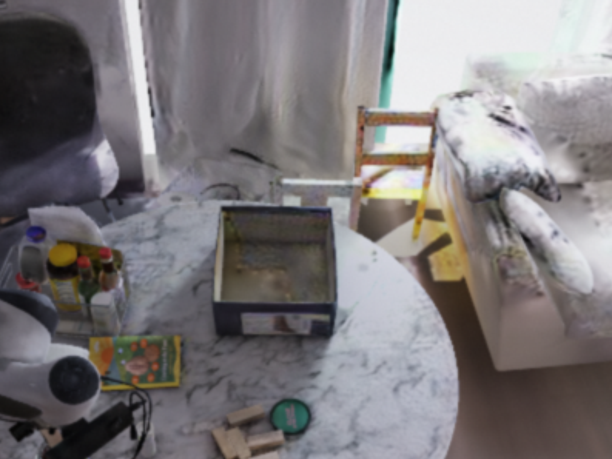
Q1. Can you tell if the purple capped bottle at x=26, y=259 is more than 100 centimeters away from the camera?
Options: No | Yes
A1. Yes

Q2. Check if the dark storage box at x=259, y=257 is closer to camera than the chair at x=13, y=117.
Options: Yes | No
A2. Yes

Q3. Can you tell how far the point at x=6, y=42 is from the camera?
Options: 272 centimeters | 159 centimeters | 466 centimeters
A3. 272 centimeters

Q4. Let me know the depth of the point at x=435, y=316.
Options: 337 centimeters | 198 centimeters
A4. 198 centimeters

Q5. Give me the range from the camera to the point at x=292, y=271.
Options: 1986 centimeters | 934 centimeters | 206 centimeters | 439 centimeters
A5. 206 centimeters

